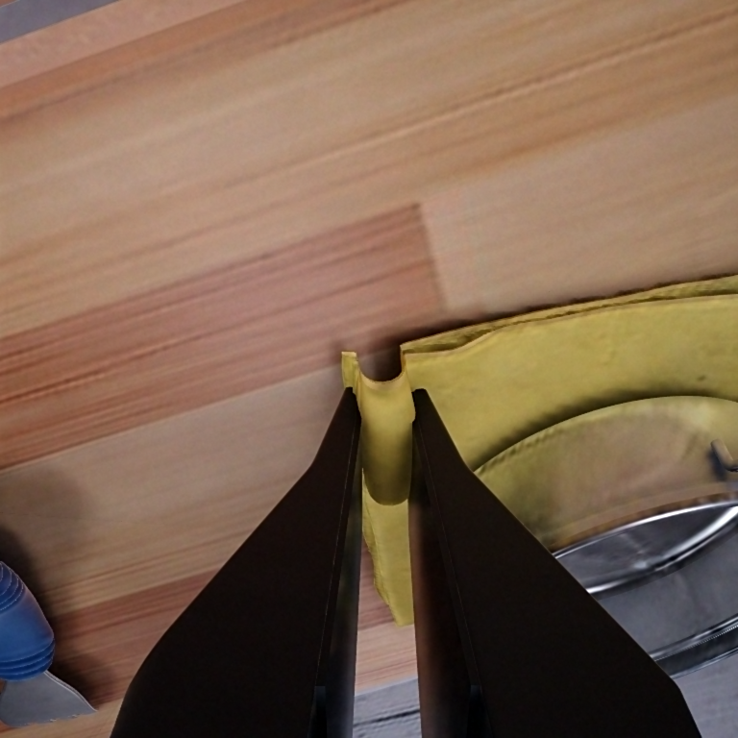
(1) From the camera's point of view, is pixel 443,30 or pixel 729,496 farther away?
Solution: pixel 729,496
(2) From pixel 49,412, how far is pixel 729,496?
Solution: 124 millimetres
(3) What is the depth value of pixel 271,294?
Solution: 129 millimetres
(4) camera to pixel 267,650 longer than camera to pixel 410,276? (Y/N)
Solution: N
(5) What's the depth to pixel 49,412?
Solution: 141 millimetres
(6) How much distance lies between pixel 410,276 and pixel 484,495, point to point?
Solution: 43 millimetres
